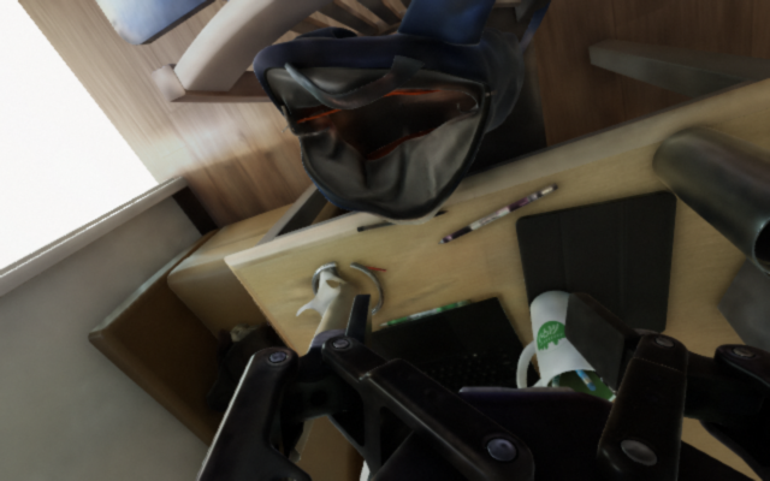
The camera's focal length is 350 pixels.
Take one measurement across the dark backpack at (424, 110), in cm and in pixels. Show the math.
Actual span: about 19.4 cm
Edges: (399, 26), (451, 195)
Apparent span = sqrt((451 - 399)^2 + (195 - 26)^2) = 177 px
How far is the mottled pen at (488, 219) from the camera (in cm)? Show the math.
Actual span: about 18.2 cm
Edges: (439, 244), (557, 185)
Apparent span = sqrt((557 - 439)^2 + (244 - 185)^2) = 132 px
Depth = focal length * actual span / apparent span = 350 * 18.2 / 132 = 48.3 cm
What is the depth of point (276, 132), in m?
1.320
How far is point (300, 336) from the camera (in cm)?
73.6
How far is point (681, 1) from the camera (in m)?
0.918
